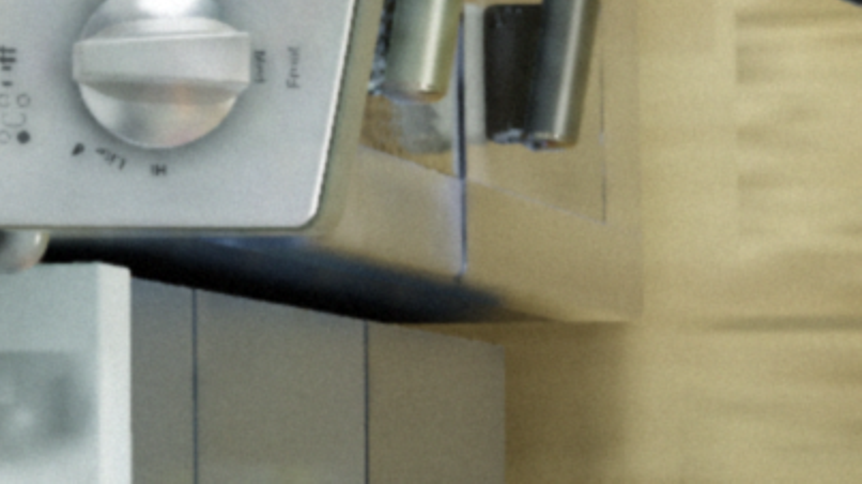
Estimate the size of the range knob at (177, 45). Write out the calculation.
Physical size ≈ 5.2 cm
Edges: (100, 123), (219, 4)
Size in pixels = √((219 − 100)² + (123 − 4)²) = 168 px
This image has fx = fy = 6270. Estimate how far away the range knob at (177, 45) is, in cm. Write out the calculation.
Distance from the camera = focal length × physical size ÷ size in pixels = 6270 × 5.2 ÷ 168 = 194.1 cm
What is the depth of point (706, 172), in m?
2.796
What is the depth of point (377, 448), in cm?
245.2
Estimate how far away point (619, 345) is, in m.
2.797
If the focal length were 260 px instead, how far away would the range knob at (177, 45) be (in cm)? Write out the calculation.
Distance from the camera = focal length × physical size ÷ size in pixels = 260 × 5.2 ÷ 168 = 8.0 cm
